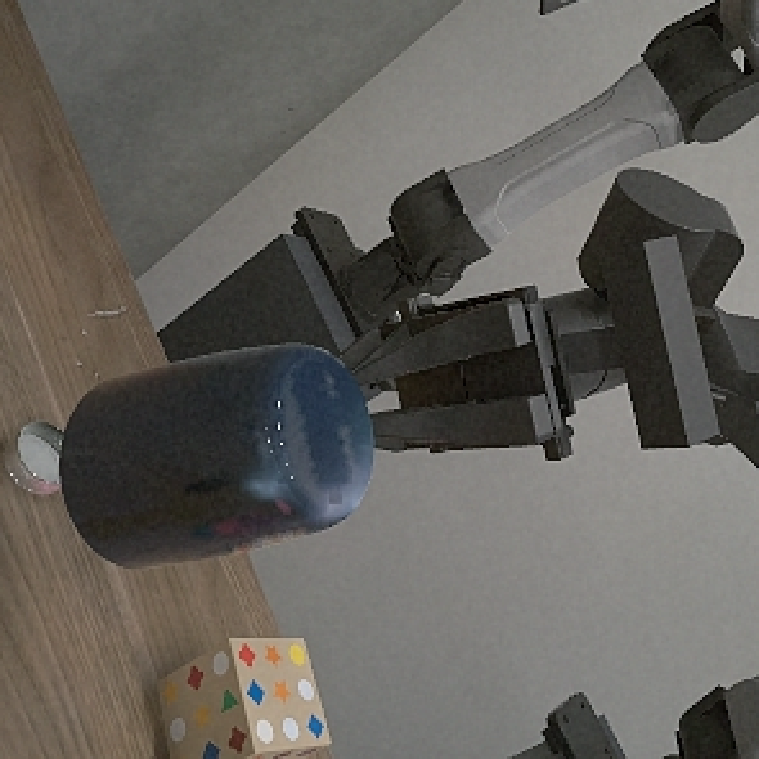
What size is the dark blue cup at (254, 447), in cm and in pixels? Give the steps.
True size: about 12.6 cm
Edges: (61, 486), (372, 424)
Apparent size = sqrt((372 - 61)^2 + (486 - 424)^2) = 317 px
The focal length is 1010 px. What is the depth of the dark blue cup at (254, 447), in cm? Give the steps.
Depth = focal length * true size / apparent size = 1010 * 12.6 / 317 = 40.1 cm
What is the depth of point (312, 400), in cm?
38.6
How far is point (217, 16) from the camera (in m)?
1.30
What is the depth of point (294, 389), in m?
0.38
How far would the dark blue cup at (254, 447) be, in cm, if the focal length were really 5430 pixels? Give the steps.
Depth = focal length * true size / apparent size = 5430 * 12.6 / 317 = 215.8 cm
